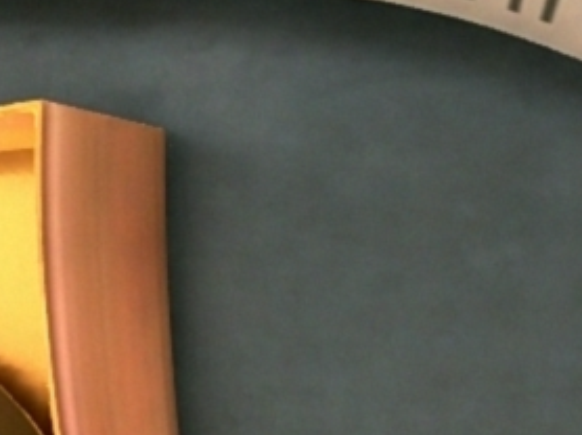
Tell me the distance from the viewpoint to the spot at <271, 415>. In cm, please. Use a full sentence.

From the lens, the spot at <271, 415> is about 11.4 cm away.

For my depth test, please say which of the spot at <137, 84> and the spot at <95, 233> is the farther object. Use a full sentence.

Between the spot at <137, 84> and the spot at <95, 233>, the one lying at greater depth is the spot at <137, 84>.

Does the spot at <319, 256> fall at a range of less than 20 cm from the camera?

Yes

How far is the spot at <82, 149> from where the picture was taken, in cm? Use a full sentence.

The depth of the spot at <82, 149> is 9.0 cm.

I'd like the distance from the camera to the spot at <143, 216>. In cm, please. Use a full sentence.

The photo places the spot at <143, 216> at a depth of 10.9 cm.

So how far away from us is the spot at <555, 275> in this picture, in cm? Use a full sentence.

From where the picture was taken, the spot at <555, 275> is about 10.0 cm away.

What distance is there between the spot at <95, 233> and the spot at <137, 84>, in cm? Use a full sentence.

The estimated distance from the spot at <137, 84> to the spot at <95, 233> is 4.0 cm.

